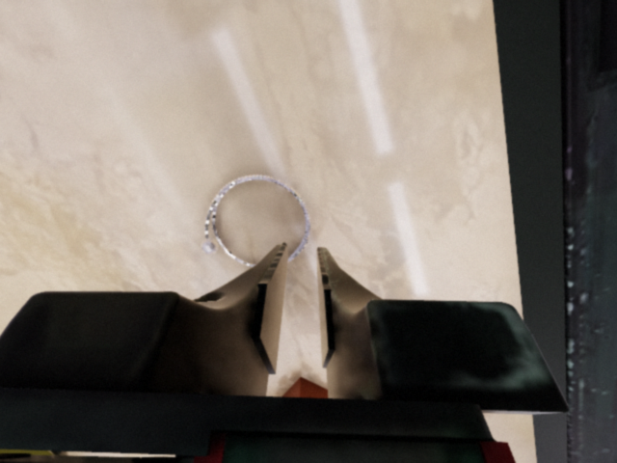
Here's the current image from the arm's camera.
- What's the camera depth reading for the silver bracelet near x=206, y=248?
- Roughly 15.2 centimetres.
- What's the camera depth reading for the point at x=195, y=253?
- Roughly 17.9 centimetres.
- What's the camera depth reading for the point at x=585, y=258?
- Roughly 18.5 centimetres.
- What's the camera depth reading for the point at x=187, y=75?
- Roughly 13.8 centimetres.
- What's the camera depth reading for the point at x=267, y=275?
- Roughly 9.8 centimetres.
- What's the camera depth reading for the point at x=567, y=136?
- Roughly 15.4 centimetres.
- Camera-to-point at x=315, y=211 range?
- 16.7 centimetres from the camera.
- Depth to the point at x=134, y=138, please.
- Roughly 15.0 centimetres.
